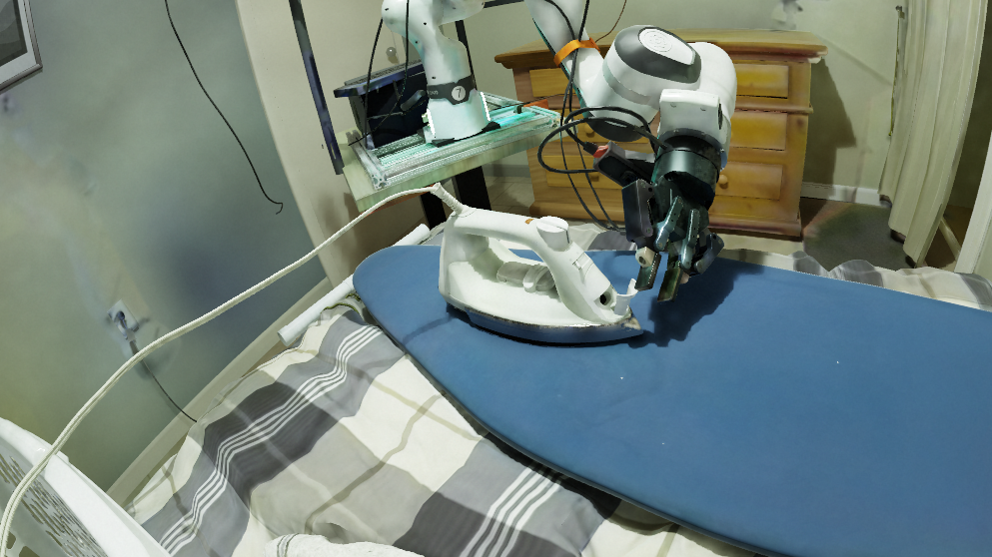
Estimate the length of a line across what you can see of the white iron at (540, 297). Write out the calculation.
True size ~ 14.3 cm
Opposite edges: (535, 344), (550, 216)
Size in the image = sqrt((550 - 535)**2 + (344 - 216)**2) = 129 px
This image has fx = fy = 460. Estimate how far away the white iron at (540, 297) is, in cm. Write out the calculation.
Depth = focal length * true size / size in the image = 460 * 14.3 / 129 = 51.0 cm
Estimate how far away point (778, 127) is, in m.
1.61
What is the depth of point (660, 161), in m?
0.49
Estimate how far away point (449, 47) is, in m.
0.96
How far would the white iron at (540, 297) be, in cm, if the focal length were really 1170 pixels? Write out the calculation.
Depth = focal length * true size / size in the image = 1170 * 14.3 / 129 = 129.7 cm
